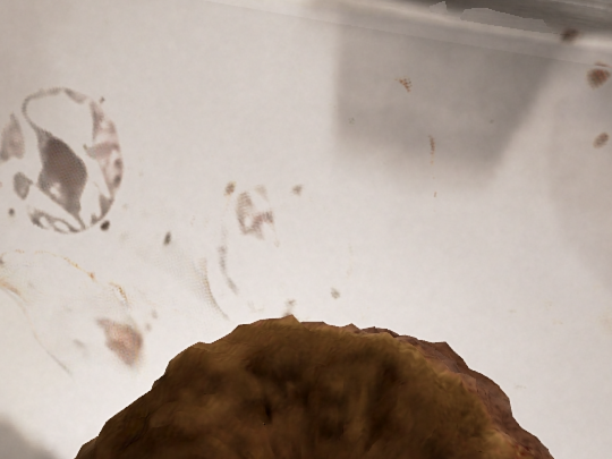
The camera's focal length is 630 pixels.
| Euclidean distance point column 6, row 400 to point column 171, row 288 (cm) | 8.1 |
| point column 423, row 270 range from camera (cm) | 21.5 |
| d(point column 393, row 271, point column 274, row 171) (cm) | 5.3 |
| point column 239, row 264 depth from viewpoint (cm) | 22.4 |
